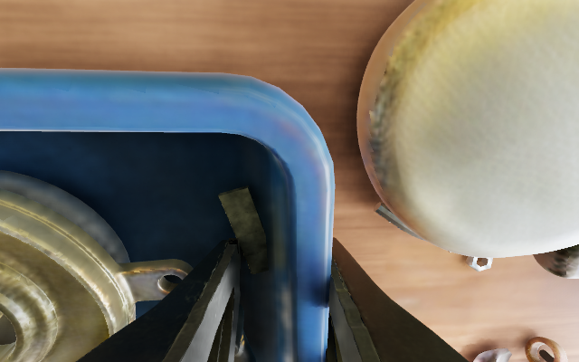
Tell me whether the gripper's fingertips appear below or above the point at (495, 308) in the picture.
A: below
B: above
B: above
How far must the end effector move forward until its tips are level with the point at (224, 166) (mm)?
7 millimetres
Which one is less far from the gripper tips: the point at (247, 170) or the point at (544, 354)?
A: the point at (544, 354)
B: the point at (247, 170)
B: the point at (247, 170)
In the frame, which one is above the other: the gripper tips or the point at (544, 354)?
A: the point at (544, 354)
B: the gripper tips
B: the gripper tips
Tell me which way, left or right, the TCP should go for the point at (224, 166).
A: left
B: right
A: left
